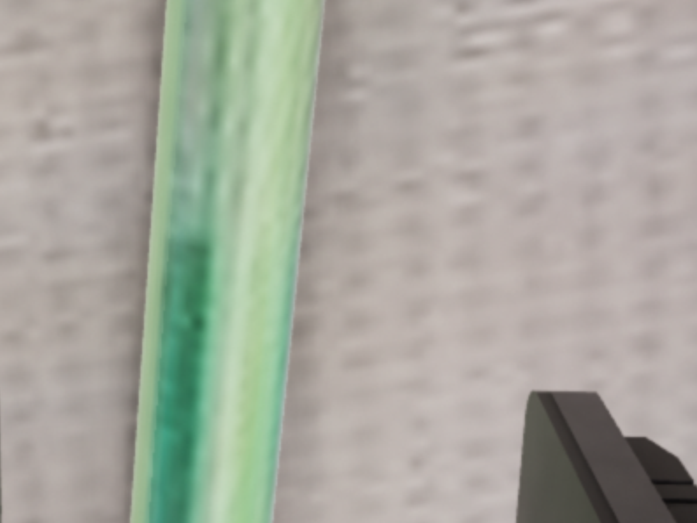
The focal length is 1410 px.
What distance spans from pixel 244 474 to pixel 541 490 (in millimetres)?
116

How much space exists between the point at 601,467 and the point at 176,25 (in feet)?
0.42

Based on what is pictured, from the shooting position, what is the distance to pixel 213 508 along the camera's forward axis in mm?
255

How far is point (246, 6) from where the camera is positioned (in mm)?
229

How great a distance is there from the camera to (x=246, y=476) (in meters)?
0.26

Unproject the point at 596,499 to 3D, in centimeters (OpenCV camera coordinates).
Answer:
(2.2, 2.1, 12.7)

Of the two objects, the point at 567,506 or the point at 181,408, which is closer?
the point at 567,506

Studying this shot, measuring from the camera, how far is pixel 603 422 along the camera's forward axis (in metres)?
0.14

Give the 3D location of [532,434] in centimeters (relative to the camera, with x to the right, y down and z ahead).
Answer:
(2.0, 1.8, 15.2)

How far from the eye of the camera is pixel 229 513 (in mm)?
256

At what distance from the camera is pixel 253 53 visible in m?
0.23

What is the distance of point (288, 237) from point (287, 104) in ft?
0.08

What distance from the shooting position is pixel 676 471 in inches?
5.62

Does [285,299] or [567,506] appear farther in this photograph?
[285,299]

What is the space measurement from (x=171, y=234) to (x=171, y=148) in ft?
0.05

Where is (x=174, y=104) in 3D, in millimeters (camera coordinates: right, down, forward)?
(-29, -27, 238)

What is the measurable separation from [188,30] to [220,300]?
4.6 centimetres

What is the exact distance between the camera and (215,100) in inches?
9.19

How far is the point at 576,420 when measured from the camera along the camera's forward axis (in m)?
0.14

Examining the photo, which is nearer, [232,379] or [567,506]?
[567,506]

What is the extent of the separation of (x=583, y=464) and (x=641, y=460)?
0.01 m
